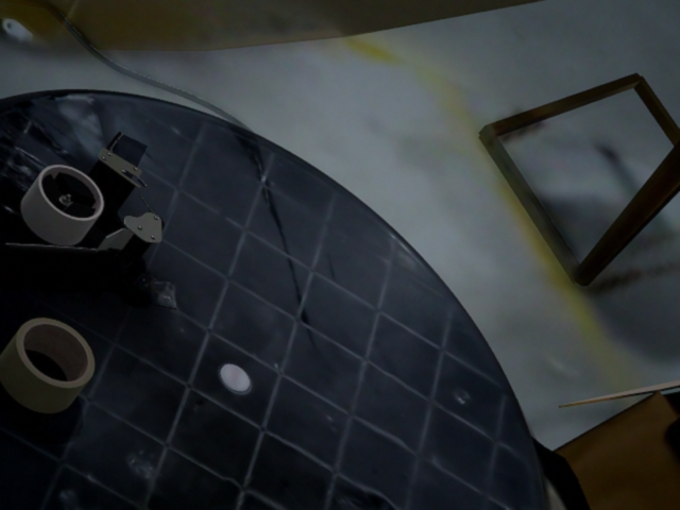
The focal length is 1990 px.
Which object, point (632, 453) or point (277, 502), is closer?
point (277, 502)

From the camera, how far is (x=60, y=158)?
242.7cm

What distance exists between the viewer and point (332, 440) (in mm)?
2372

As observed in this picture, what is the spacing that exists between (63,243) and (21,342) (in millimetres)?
220

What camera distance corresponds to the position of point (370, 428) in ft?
7.964

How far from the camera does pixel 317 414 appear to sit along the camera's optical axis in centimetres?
238.6

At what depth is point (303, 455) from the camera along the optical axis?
2332 mm

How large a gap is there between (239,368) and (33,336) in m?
0.287

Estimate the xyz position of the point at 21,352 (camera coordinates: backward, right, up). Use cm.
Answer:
(-212.8, -34.0, -10.4)

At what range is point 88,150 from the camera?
8.093 ft

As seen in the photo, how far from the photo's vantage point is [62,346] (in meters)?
2.200

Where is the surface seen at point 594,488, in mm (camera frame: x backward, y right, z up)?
(-3175, 406, -372)

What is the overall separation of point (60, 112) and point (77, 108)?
0.029 meters

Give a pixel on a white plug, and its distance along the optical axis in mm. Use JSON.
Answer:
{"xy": [13, 36], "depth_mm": 3620}

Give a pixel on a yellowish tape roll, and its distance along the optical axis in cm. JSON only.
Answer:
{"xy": [79, 366], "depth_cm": 218.9}

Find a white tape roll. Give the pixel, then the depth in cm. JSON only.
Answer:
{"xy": [52, 231], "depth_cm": 231.0}

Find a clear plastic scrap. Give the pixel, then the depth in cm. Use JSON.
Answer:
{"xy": [157, 291], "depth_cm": 236.6}

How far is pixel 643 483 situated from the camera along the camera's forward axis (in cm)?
315.6

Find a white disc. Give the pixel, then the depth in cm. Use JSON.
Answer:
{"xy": [236, 376], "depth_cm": 235.3}

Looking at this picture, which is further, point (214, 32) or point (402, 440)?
point (214, 32)

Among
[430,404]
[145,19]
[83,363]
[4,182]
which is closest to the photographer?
[83,363]

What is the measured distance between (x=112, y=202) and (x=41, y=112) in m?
0.159
